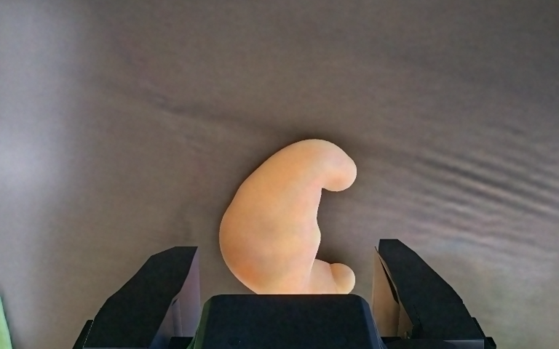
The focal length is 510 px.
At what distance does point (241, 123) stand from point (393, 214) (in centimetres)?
6.4

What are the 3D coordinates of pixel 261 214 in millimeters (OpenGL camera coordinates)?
(-6, -13, -161)

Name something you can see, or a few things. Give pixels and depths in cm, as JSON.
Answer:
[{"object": "orange croissant", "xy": [274, 244], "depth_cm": 16.1}]

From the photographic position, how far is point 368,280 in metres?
0.196

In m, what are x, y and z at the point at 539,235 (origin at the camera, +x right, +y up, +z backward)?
(0.096, -0.023, -0.189)

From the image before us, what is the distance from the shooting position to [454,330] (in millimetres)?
110

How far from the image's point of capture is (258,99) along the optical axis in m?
0.168

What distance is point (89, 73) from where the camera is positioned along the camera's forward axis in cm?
16.4

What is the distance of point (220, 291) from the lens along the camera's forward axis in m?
0.198

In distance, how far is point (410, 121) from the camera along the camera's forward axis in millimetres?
171

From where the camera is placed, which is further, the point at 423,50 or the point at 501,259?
the point at 501,259

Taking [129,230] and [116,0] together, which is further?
[129,230]

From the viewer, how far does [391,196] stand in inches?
7.17

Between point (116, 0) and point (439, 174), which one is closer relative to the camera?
point (116, 0)

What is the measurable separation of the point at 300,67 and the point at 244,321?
0.102 metres

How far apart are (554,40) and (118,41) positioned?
0.137 metres

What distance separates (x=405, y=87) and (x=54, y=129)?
0.386 feet

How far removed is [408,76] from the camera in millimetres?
165
